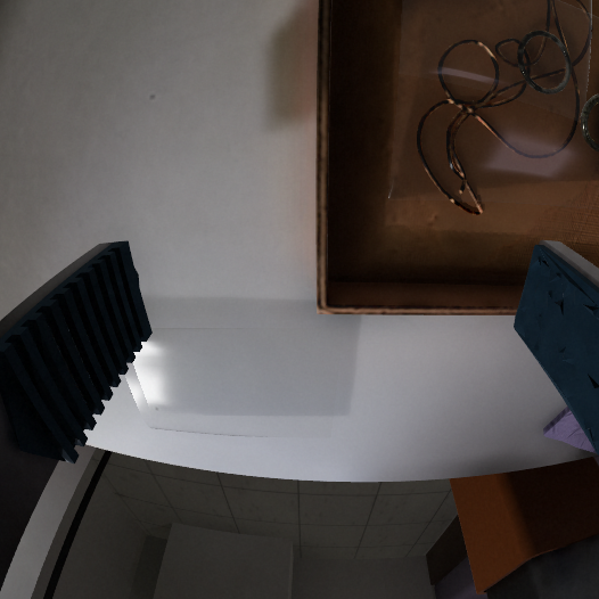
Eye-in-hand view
Is the surface at (364, 247) left or right of the gripper, and by how much?
Answer: Right 0.010 m
How do I get my jaws over to the small clear bag at (243, 380)? Need all three directions.
A. right 0.031 m, down 0.049 m, forward 0.024 m
B. left 0.031 m, up 0.049 m, forward 0.024 m
C. left 0.031 m, down 0.049 m, forward 0.024 m
D. right 0.031 m, up 0.049 m, forward 0.024 m
Answer: C.
Find how much the surface at (372, 294) is above or below the end effector axis, per the wrist camera.
Answer: Down 0.014 m
What's the along-axis gap between the gripper tips and the surface at (372, 294)?
Answer: 0.023 m
Horizontal alignment with the surface at (372, 294) requires moving which way, left or right?
A. left
B. right
Answer: B.
depth of the surface at (364, 247)
A. 0.220 m
B. 0.069 m
C. 0.101 m
D. 0.149 m
Answer: C.
